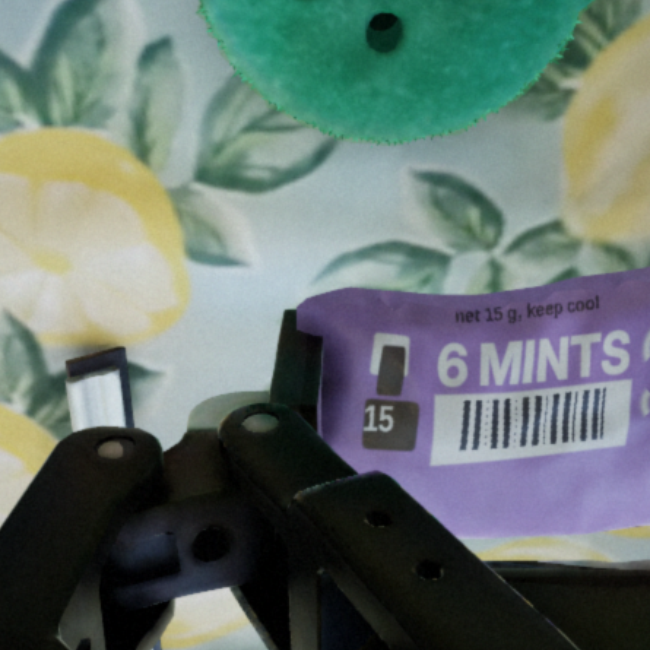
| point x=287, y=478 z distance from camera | 4 inches |
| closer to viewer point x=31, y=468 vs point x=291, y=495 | point x=291, y=495 |
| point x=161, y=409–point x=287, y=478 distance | 8 inches |
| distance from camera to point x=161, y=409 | 12 inches |
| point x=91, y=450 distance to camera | 5 inches |
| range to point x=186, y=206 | 11 inches |
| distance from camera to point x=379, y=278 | 11 inches |
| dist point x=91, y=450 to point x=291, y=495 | 1 inch |
